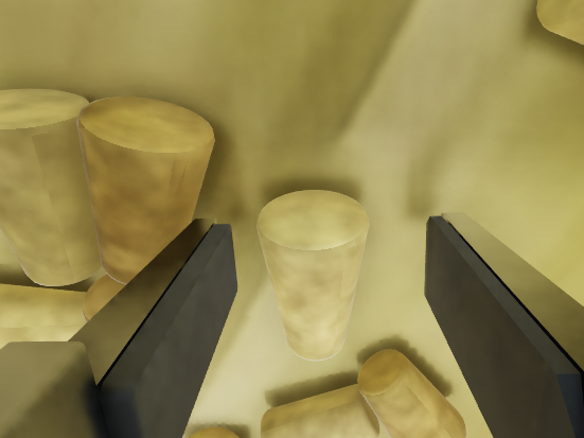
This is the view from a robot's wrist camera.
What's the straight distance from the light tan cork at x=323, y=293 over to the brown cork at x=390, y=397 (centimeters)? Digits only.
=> 4.1
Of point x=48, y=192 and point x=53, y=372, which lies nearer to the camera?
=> point x=53, y=372
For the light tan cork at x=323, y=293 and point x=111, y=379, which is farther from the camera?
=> light tan cork at x=323, y=293
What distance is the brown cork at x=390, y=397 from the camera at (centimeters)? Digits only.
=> 9.9
